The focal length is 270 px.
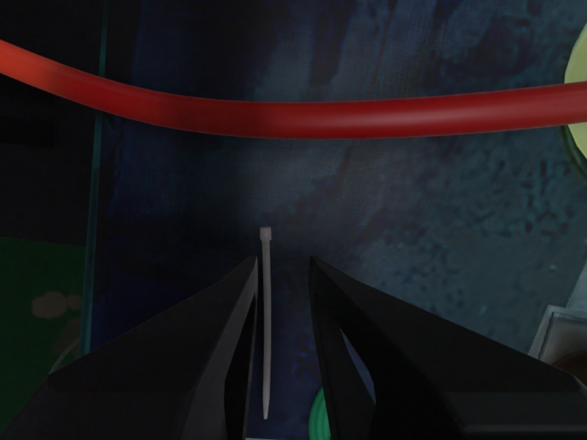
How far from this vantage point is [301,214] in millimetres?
121

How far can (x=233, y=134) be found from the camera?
0.076 meters

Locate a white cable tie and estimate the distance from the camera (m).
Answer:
(267, 292), 0.125 m

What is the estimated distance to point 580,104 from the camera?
0.223 ft

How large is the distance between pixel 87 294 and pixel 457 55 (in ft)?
0.640

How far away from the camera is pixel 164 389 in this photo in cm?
2.9

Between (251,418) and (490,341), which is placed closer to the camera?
(490,341)

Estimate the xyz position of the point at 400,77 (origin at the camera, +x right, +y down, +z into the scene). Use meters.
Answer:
(0.043, -0.060, 0.114)

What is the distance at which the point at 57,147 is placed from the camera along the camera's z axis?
0.553 metres

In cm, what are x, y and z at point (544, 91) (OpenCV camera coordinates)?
(5.8, -3.1, 6.8)

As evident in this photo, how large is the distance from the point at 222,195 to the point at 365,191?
0.064 metres

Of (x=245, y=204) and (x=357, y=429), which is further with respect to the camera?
(x=245, y=204)

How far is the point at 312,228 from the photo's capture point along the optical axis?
12.3cm

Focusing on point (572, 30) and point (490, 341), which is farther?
point (572, 30)

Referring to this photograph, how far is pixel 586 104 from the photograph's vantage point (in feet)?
0.223

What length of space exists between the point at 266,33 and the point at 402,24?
55 millimetres

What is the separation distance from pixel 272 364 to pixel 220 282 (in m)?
0.089

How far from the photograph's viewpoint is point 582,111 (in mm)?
69
